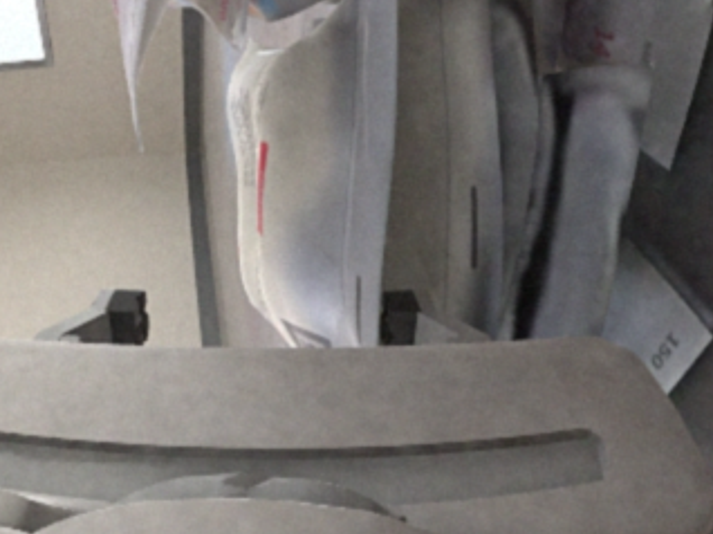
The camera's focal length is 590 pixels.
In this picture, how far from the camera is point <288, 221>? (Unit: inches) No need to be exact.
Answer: Roughly 9 inches.
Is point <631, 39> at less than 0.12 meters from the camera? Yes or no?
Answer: No.
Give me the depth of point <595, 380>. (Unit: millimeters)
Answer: Roughly 135 millimeters.
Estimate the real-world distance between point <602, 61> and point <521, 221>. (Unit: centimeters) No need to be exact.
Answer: Roughly 10 centimeters.
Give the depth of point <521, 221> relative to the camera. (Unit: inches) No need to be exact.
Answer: Roughly 7 inches.
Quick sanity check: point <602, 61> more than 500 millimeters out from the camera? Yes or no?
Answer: No.
